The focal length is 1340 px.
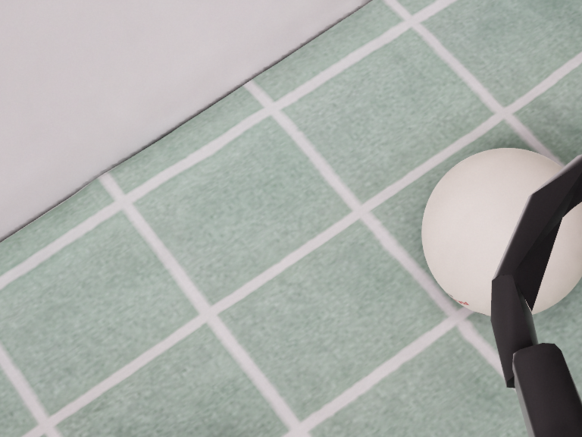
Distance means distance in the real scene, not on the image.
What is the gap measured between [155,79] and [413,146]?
71mm

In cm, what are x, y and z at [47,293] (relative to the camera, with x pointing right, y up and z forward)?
(-6.2, -1.9, 34.3)

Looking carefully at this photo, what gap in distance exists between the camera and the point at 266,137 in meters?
0.360

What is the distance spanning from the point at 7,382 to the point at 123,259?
0.043m

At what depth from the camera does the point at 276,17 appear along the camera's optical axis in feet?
1.202

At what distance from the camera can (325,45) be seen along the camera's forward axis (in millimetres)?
375

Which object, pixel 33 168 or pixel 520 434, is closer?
pixel 520 434

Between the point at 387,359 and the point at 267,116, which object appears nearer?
the point at 387,359

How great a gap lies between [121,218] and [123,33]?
1.95 inches

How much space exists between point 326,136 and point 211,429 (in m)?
0.086

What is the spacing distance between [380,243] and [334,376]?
1.51 inches

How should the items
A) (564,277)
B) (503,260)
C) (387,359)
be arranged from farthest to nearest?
1. (387,359)
2. (564,277)
3. (503,260)

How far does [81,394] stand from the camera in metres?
0.330

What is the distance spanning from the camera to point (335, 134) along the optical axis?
35.8cm

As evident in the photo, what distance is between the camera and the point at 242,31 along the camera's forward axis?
1.186 feet

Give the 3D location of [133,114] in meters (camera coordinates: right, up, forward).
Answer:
(-0.042, 0.028, 0.358)

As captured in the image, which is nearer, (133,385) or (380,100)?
(133,385)

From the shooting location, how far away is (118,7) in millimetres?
326

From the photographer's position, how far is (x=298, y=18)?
373mm

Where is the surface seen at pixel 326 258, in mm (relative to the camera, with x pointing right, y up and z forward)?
(9, -10, 341)

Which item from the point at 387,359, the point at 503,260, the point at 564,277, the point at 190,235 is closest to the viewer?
the point at 503,260

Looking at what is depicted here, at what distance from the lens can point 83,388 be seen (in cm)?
33.1

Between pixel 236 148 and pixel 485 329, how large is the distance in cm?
8.4
